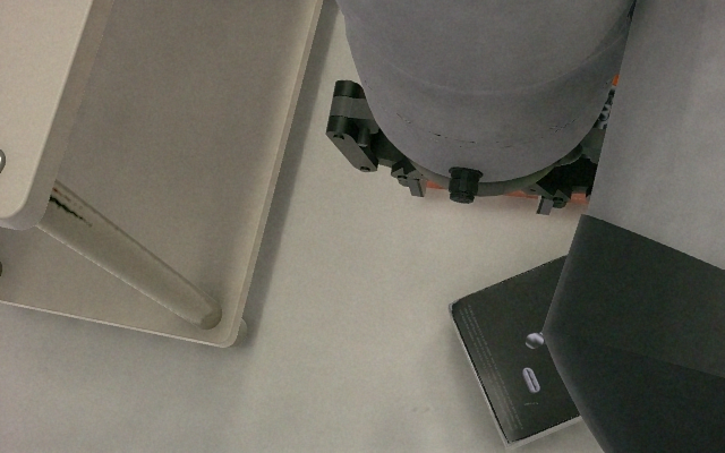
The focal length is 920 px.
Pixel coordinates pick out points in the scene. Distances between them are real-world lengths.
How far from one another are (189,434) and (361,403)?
125 millimetres

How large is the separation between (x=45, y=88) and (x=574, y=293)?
0.232 m

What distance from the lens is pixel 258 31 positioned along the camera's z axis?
2.191 feet

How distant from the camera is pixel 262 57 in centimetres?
66.1

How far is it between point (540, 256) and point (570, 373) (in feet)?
1.551

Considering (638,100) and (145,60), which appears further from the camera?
(145,60)

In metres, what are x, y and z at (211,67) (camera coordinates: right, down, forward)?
(-0.109, -0.115, 0.664)

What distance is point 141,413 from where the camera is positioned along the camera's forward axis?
2.180ft

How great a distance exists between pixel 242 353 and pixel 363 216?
5.26 inches

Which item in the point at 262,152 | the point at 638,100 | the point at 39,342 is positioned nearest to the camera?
the point at 638,100

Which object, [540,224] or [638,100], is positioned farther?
[540,224]

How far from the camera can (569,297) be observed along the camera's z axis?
0.643ft

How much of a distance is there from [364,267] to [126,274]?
24.4 cm

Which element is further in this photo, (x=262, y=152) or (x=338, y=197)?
(x=338, y=197)

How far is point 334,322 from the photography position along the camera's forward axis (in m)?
0.666

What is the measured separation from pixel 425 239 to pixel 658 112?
48.7 cm

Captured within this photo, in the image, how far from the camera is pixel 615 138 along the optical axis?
0.672ft

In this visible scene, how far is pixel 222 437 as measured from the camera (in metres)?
0.652

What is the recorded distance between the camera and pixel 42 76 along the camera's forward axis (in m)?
0.347

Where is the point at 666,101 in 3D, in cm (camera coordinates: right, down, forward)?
(6.2, -2.6, 18.9)

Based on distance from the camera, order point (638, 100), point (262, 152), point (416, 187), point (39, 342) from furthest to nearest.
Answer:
point (39, 342) → point (262, 152) → point (416, 187) → point (638, 100)

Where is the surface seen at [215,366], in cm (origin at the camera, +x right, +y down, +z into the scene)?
(-10.6, 10.1, 66.8)

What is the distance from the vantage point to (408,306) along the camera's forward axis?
0.663m
